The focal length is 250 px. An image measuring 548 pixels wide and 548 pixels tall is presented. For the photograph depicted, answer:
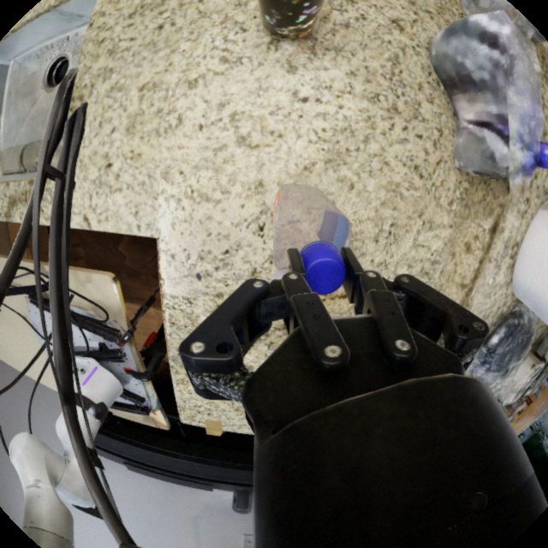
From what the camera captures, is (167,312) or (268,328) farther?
(167,312)

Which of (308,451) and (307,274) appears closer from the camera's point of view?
(308,451)

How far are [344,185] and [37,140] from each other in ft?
2.493

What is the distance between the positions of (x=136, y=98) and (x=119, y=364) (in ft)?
2.172

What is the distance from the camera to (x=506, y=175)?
18.4 cm

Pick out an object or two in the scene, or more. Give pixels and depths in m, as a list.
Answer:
- blue capped water bottle (300,210): 0.179 m

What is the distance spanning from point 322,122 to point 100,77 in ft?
1.131

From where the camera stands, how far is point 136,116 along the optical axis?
26.2cm

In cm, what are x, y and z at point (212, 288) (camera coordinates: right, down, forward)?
(-9.8, 2.3, 38.7)

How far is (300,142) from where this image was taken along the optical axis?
28.8cm

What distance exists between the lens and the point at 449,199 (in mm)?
313

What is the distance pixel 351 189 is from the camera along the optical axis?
1.033ft

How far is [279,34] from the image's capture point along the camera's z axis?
0.678 ft

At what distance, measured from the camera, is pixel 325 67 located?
0.237 m

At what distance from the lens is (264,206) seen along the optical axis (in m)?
0.328

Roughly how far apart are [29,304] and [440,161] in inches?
42.40

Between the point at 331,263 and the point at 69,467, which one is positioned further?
the point at 69,467

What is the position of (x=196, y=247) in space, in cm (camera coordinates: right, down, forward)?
(-11.5, -3.9, 35.6)
